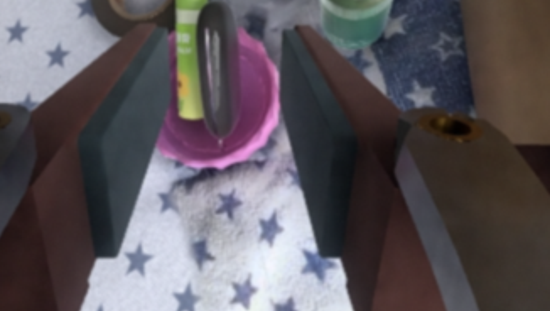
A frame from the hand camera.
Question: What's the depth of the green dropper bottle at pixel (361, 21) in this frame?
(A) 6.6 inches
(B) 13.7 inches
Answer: A

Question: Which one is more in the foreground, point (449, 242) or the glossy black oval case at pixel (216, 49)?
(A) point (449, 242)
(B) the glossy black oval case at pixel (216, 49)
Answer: A

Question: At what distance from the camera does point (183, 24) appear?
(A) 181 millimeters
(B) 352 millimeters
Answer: A

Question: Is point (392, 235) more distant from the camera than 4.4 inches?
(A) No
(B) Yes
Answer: A

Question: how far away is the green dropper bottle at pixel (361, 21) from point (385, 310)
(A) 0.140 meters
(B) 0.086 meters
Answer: A

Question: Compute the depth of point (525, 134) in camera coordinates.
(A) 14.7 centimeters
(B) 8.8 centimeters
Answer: A

